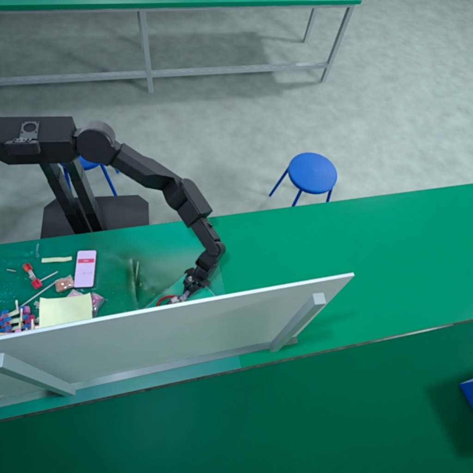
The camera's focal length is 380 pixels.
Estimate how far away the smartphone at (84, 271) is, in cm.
166.0
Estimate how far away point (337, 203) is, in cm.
185.6
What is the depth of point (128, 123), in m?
2.929
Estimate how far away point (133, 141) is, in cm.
285.0
